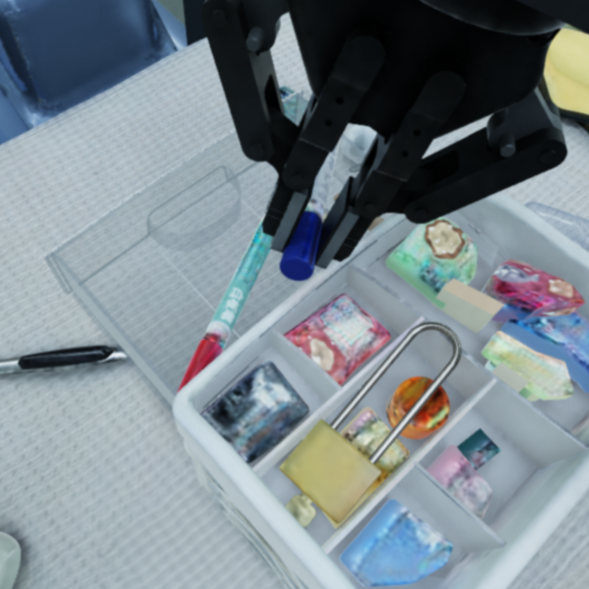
Query: Guess how far the silver ladle at (87, 360) is from the lens. Reply in plain English.
Result: In this image, the depth of the silver ladle at (87, 360) is roughly 19.3 inches.
Query: The brass padlock at (341, 479) from the silver ladle at (87, 360), distance? Reply in plain English.
Result: Between the brass padlock at (341, 479) and the silver ladle at (87, 360), the distance is 11.5 inches.
Query: Which has the larger distance to the camera, the green packet at (454, 255) or pixel (363, 142)? Reply in plain English.
Result: Between pixel (363, 142) and the green packet at (454, 255), the one that lies farther from the camera is pixel (363, 142).
